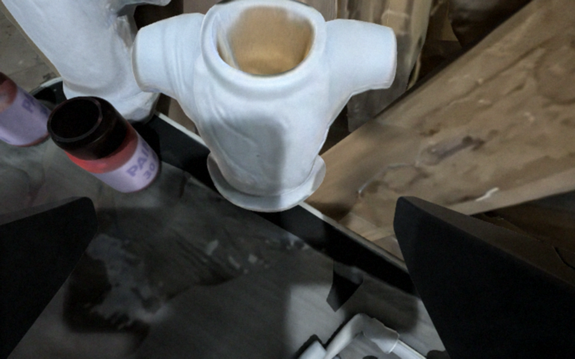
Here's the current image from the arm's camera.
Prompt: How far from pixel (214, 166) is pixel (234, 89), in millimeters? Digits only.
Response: 78

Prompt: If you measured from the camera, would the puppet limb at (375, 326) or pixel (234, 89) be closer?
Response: pixel (234, 89)

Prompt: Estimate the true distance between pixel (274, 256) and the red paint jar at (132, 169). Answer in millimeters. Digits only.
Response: 99

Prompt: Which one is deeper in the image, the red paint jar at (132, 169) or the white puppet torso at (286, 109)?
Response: red paint jar

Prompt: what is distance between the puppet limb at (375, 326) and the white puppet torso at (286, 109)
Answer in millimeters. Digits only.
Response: 124

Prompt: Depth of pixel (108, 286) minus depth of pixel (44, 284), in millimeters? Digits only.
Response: 103

